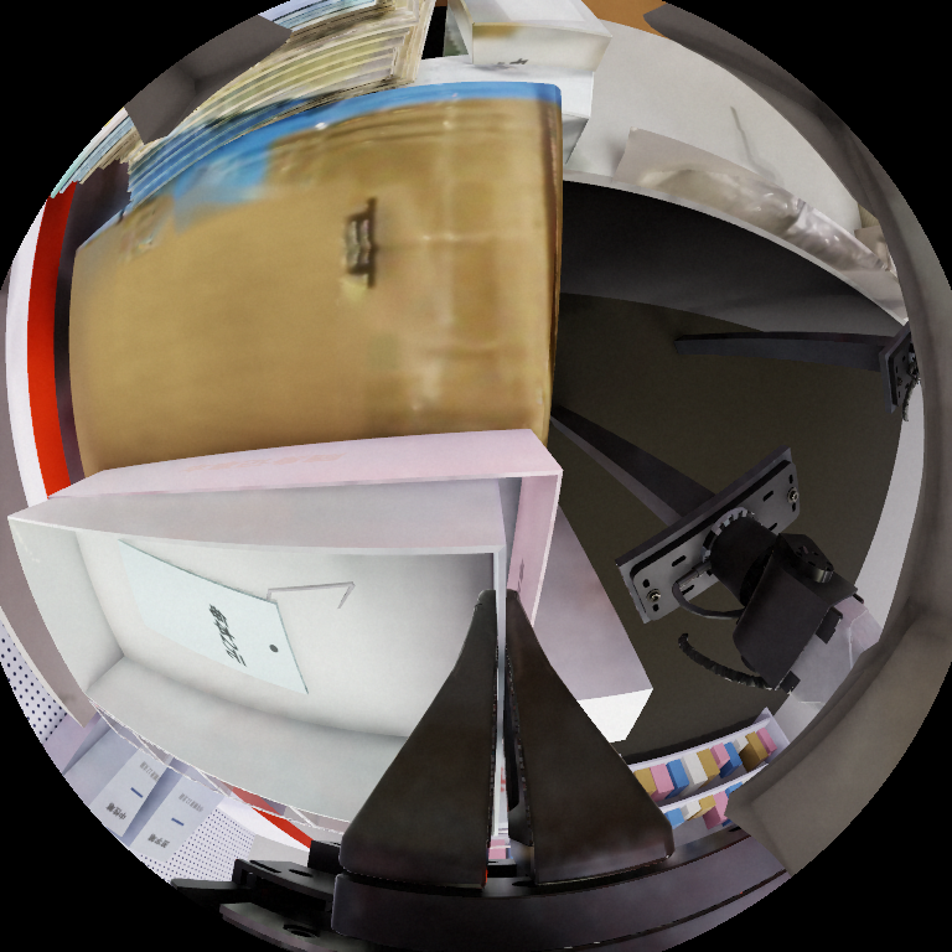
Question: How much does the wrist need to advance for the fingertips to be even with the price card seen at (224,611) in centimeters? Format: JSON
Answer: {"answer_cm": 1.6}

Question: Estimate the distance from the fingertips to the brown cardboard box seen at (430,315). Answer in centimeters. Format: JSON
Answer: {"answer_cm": 13.4}

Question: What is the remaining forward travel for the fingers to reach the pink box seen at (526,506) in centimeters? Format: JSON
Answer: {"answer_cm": 6.8}

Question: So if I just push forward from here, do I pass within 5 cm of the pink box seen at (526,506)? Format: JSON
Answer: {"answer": true}

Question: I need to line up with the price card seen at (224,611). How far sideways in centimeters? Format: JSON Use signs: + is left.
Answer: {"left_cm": 13.7}

